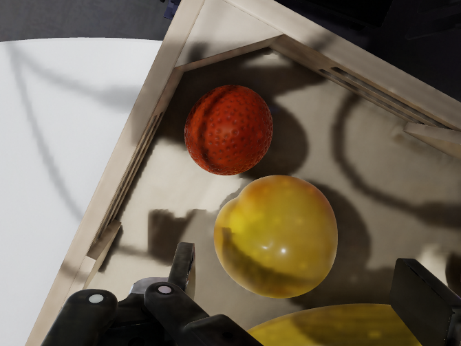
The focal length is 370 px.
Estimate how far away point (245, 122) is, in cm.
15.7
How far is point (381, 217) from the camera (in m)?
0.211
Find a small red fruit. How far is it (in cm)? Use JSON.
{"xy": [219, 139], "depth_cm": 15.8}
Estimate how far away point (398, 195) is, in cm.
20.7
